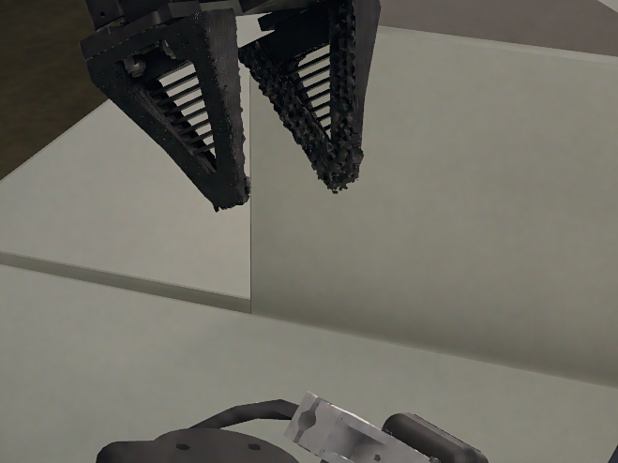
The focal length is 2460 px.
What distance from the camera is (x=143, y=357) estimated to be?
59.24 inches

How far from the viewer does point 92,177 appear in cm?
176.1

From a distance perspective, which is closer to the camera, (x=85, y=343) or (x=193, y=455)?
(x=193, y=455)

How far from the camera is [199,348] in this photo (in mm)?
1517

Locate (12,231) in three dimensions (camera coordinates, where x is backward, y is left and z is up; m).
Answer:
(-1.674, 0.201, 0.000)

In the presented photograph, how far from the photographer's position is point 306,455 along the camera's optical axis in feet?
4.585

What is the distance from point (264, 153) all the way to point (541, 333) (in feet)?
0.660

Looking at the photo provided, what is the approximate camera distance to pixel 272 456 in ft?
2.912

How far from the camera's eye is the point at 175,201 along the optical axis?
1.724m

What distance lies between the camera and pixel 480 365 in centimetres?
149.9

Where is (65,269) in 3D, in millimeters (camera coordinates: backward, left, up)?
(-1627, 161, -25)

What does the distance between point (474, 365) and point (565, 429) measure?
92 mm

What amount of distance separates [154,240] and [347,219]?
20.4cm

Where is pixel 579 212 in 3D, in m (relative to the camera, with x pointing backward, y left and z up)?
(-1.442, -0.158, 0.011)

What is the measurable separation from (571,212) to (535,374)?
109mm

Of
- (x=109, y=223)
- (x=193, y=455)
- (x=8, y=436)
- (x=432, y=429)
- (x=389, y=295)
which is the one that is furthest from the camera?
(x=109, y=223)

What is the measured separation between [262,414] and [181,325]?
1.846ft

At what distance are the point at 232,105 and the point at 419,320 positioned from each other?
0.563 metres

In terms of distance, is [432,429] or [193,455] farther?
[432,429]

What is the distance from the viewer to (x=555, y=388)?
147.3 centimetres

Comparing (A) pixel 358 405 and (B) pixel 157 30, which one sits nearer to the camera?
(B) pixel 157 30

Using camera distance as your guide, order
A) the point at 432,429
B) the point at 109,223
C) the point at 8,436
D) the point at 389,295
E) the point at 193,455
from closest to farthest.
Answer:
the point at 193,455 → the point at 432,429 → the point at 8,436 → the point at 389,295 → the point at 109,223

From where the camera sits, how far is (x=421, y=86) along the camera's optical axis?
1.447m
